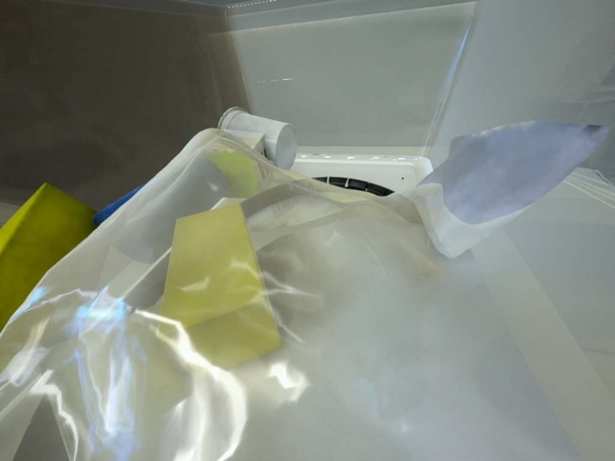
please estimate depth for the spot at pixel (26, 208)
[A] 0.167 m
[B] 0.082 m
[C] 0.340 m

B

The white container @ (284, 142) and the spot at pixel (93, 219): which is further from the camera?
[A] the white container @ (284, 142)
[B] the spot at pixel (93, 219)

A

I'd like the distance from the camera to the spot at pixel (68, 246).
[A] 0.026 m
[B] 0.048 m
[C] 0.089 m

C

